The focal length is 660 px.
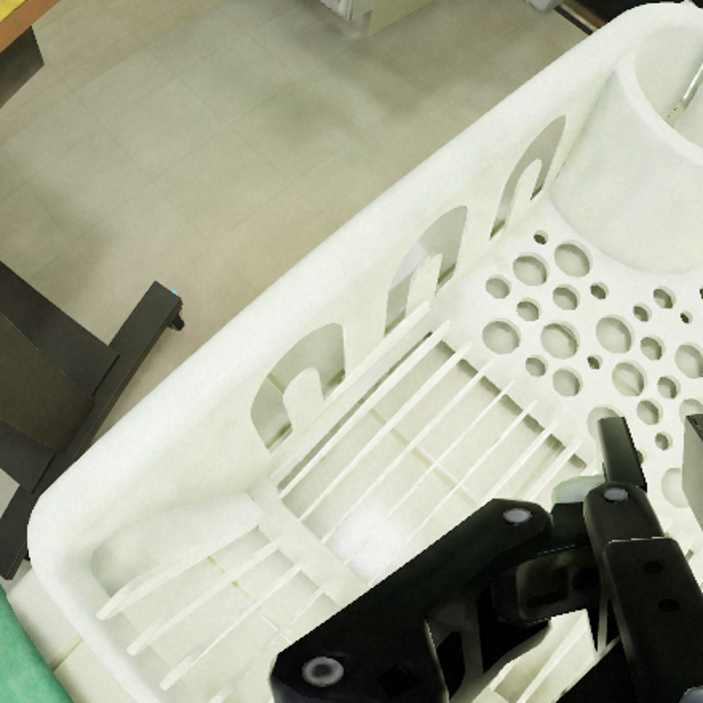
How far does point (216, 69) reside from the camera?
5.130 ft

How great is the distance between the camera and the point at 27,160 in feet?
4.728

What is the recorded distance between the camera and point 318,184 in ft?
4.791

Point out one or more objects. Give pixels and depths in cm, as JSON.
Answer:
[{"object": "white dish rack", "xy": [614, 101], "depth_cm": 30.3}]

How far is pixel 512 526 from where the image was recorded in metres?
0.107

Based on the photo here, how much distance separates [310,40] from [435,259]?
1534 mm

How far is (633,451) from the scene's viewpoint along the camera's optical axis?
0.132 m

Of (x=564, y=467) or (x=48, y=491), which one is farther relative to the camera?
(x=564, y=467)

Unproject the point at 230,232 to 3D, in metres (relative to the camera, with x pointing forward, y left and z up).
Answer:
(1.405, 0.265, 0.250)

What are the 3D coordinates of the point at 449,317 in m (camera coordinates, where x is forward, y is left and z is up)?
(0.347, -0.052, 0.018)

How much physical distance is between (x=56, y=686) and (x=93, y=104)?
153.2cm

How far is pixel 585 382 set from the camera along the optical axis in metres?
0.338

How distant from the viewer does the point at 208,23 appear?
1621mm

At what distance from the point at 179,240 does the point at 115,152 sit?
30.2 centimetres

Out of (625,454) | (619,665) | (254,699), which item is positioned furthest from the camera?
(254,699)

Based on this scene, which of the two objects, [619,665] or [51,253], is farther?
[51,253]

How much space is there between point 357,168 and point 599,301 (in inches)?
47.20

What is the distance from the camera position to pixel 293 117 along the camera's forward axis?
1523mm
